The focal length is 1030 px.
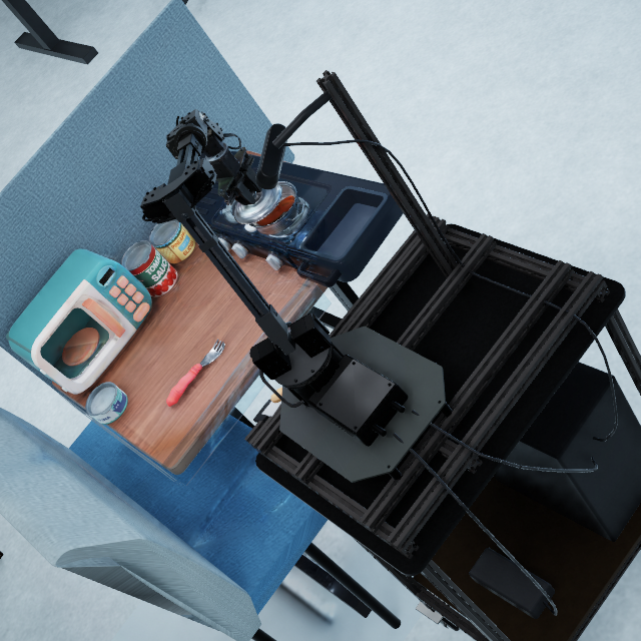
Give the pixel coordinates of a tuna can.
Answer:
[110,402]

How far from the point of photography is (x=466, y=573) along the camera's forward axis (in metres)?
1.835

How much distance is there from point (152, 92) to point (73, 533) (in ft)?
2.680

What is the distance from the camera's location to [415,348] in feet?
4.956

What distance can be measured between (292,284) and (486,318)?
1.182 ft

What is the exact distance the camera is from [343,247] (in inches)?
66.46

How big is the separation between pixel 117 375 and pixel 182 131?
493 mm

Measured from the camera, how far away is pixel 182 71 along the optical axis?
189.0 cm

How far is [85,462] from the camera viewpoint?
6.586 feet

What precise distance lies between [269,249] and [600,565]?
76.7 centimetres

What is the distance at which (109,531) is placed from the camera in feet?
4.837

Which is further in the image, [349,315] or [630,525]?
[630,525]

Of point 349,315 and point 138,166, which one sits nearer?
point 349,315

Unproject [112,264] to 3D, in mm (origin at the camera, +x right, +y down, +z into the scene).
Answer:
(-357, -95, 1763)

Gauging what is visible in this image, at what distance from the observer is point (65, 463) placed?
5.593 ft

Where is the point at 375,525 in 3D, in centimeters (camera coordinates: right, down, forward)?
(7.2, 27.0, 135.6)

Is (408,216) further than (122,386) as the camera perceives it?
No

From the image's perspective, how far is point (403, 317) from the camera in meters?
1.588
